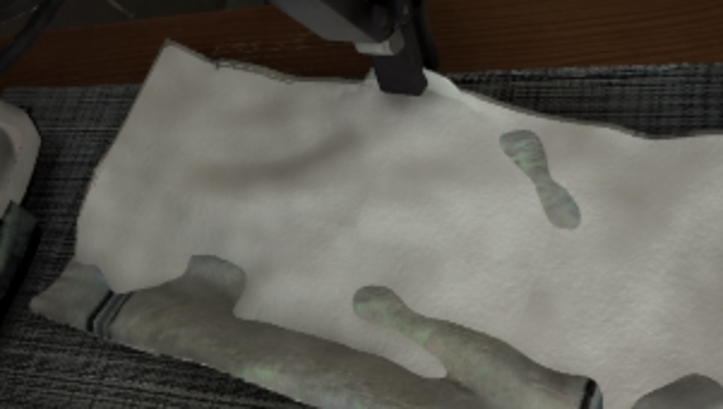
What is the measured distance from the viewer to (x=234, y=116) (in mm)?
474

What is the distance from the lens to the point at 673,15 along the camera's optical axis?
44.3 centimetres

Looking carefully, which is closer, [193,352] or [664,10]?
[193,352]

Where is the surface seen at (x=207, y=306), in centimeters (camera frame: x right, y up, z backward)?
(-6.7, -4.4, -43.4)

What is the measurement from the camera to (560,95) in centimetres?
44.0

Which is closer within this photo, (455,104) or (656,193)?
(656,193)

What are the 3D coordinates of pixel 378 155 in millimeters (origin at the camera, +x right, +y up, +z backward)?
(7, 21, -427)

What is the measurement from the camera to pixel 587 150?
402mm

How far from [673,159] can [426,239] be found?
10.4cm

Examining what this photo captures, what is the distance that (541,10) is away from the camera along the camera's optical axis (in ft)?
1.554

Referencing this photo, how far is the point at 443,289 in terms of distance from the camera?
1.278 ft

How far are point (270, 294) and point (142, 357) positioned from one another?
2.79 inches

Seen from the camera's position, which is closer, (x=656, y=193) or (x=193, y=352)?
(x=656, y=193)

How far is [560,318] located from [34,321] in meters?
0.259

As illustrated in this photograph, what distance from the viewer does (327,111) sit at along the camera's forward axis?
455mm

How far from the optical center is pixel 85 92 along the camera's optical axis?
0.564m

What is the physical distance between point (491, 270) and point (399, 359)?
0.050 meters
